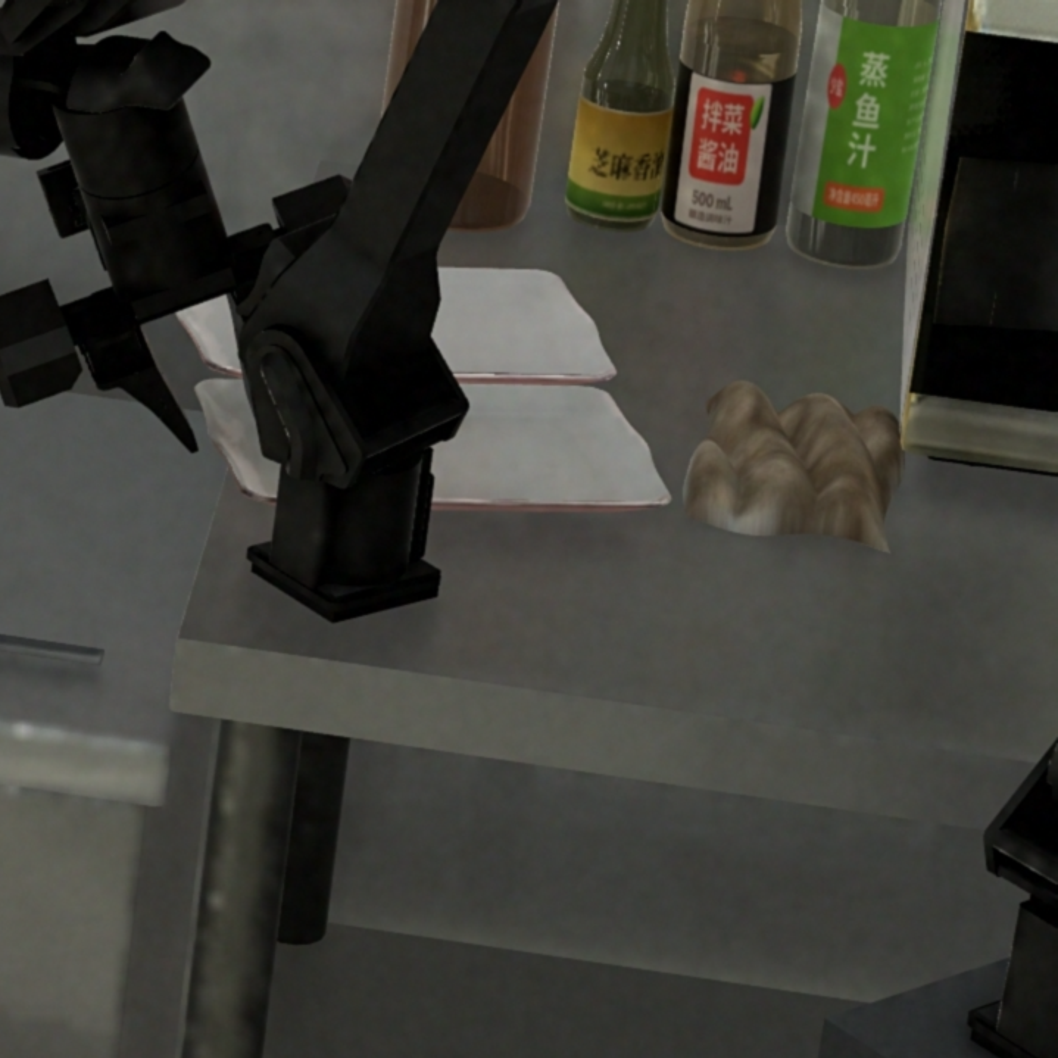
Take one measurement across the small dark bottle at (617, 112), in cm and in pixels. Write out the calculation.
Actual size ≈ 4.8 cm
Edges: (578, 107), (670, 120)
Size in pixels = √((670 - 578)² + (120 - 107)²) = 93 px
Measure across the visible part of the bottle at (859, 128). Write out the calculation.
Actual size ≈ 6.1 cm
Edges: (801, 120), (919, 138)
Size in pixels = √((919 - 801)² + (138 - 120)²) = 119 px
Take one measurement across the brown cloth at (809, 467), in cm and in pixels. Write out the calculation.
Actual size ≈ 10.3 cm
Edges: (696, 449), (900, 482)
Size in pixels = √((900 - 696)² + (482 - 449)²) = 207 px
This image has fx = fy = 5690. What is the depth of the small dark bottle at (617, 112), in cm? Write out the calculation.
Depth = focal length × actual size / size in pixels = 5690 × 4.8 / 93 = 293.7 cm
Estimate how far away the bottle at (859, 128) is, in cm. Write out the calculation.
Depth = focal length × actual size / size in pixels = 5690 × 6.1 / 119 = 291.7 cm
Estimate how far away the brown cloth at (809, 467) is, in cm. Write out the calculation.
Depth = focal length × actual size / size in pixels = 5690 × 10.3 / 207 = 283.1 cm
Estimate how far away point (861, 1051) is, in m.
2.230
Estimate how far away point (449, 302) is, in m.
2.858
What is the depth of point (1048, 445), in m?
2.684
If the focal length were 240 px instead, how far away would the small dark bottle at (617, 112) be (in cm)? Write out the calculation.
Depth = focal length × actual size / size in pixels = 240 × 4.8 / 93 = 12.4 cm
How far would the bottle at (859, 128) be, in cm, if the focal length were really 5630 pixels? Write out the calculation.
Depth = focal length × actual size / size in pixels = 5630 × 6.1 / 119 = 288.6 cm
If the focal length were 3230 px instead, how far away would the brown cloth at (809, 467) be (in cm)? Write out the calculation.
Depth = focal length × actual size / size in pixels = 3230 × 10.3 / 207 = 160.7 cm
